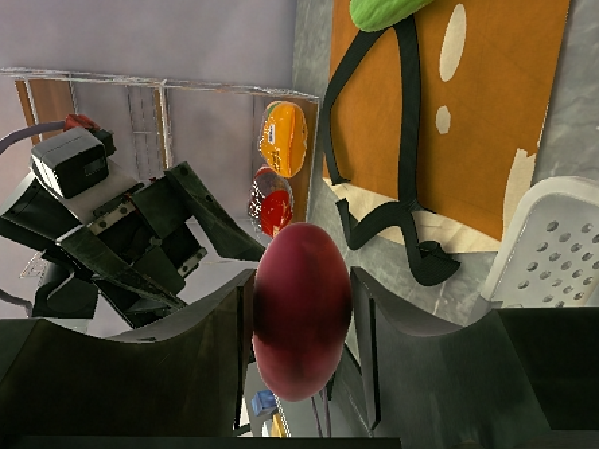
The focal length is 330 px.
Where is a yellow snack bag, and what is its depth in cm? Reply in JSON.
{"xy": [290, 128], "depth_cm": 51.1}
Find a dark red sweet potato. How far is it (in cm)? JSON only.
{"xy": [302, 360], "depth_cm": 13.6}
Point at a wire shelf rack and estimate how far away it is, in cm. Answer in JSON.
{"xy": [41, 89], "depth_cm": 46.9}
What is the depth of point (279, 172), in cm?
55.2
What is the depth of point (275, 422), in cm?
115.1
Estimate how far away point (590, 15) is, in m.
0.19
